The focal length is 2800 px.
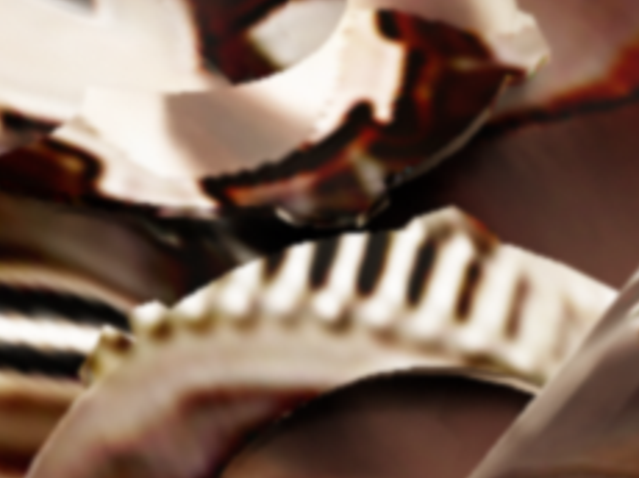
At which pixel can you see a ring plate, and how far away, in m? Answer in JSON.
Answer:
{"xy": [443, 18], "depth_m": 0.334}

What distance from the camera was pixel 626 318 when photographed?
10.47 inches

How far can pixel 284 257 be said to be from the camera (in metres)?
0.30

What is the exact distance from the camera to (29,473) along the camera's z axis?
27.1 centimetres

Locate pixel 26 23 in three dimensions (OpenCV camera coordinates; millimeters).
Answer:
(-31, -22, 294)

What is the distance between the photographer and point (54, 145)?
0.28m

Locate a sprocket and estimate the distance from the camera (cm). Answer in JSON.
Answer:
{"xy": [470, 284], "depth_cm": 30.7}

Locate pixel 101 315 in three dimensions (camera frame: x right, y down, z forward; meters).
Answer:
(-0.022, 0.008, 0.282)

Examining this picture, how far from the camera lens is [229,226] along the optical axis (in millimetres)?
305

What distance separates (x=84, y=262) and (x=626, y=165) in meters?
0.09

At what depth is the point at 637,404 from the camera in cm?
24.8

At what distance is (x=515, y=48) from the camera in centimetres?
33.3

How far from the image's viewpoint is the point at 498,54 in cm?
33.1
